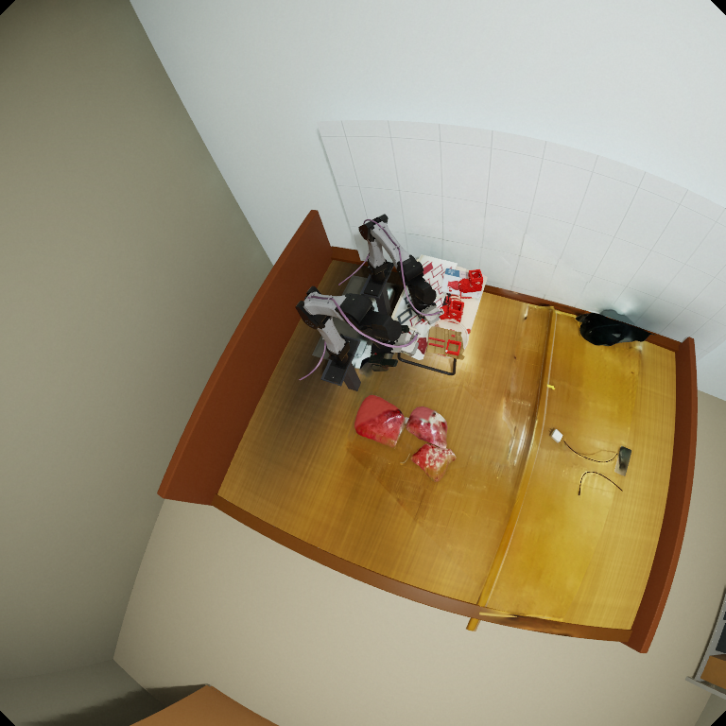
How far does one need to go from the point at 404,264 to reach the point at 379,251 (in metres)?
0.26

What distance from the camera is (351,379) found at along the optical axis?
5.342ft

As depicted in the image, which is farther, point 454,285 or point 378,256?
point 454,285

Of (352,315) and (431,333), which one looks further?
(431,333)

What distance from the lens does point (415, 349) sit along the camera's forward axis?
3.253 ft

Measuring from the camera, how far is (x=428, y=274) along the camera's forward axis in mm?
1621

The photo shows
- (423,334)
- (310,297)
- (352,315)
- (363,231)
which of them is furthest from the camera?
(423,334)

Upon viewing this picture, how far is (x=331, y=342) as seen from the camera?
1283 millimetres

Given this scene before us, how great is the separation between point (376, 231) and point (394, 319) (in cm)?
45.4

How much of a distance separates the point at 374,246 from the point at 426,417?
0.82 metres

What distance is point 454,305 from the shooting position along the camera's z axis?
146.4 centimetres

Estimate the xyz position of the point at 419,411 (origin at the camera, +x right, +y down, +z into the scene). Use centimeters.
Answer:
(27.0, 23.3, 163.5)

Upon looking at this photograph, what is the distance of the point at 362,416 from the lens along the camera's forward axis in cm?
167.0

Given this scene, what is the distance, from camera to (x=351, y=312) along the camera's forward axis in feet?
3.02

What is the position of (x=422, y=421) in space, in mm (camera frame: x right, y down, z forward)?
(280, 276, 1612)

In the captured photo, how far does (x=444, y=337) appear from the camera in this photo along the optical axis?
140.7 centimetres

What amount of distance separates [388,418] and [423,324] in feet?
1.57

